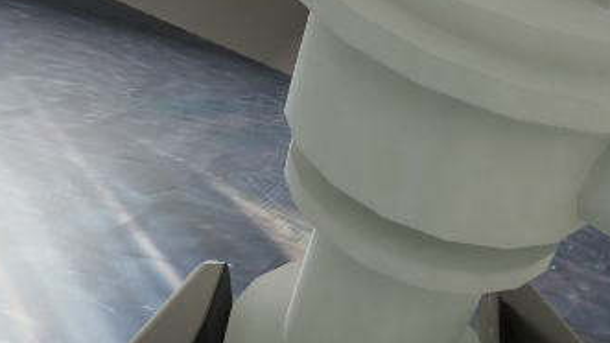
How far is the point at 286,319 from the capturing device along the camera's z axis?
113mm

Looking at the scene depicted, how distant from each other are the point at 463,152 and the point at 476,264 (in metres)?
0.014

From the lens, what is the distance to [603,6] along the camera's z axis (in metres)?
0.076

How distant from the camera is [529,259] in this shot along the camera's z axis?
93 mm

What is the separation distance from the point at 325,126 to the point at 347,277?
0.019m

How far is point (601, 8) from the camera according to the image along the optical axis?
7.6cm

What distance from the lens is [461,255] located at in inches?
3.58

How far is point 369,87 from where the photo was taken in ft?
0.268

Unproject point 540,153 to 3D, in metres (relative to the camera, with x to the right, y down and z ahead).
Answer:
(0.019, -0.001, 0.080)

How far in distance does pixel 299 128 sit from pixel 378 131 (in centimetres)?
1.0

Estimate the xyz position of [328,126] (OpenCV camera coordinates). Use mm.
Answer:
(2, -4, 87)

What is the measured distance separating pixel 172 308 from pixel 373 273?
21mm

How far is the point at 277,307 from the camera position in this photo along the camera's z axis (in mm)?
116

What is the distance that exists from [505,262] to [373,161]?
17 millimetres

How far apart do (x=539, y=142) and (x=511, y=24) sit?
0.036 ft

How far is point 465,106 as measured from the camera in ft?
0.257

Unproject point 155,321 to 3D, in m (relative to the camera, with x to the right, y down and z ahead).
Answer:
(-0.014, 0.014, 0.100)

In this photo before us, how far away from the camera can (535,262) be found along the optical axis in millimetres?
93
